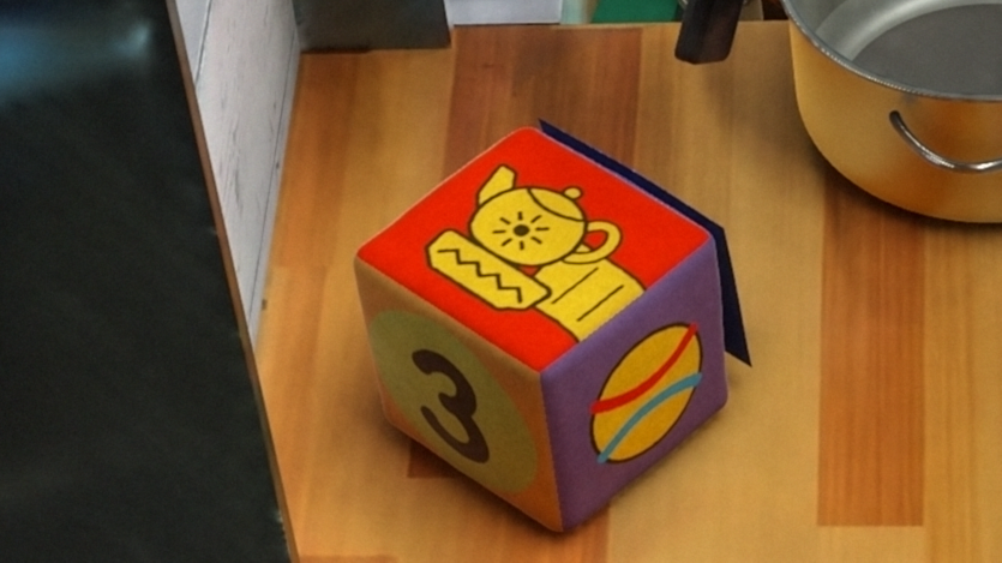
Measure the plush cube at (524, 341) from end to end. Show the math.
Real span: about 10.8 cm
Opposite edges: (409, 434), (692, 207)
Span in pixels = sqrt((692 - 409)^2 + (434 - 207)^2) = 363 px
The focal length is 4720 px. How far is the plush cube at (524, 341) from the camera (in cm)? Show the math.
Distance = focal length * real span / span in pixels = 4720 * 10.8 / 363 = 140.4 cm
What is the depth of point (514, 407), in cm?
132.8
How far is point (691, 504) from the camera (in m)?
1.37
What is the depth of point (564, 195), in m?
1.36
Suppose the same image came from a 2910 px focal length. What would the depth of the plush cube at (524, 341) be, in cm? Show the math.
Distance = focal length * real span / span in pixels = 2910 * 10.8 / 363 = 86.6 cm
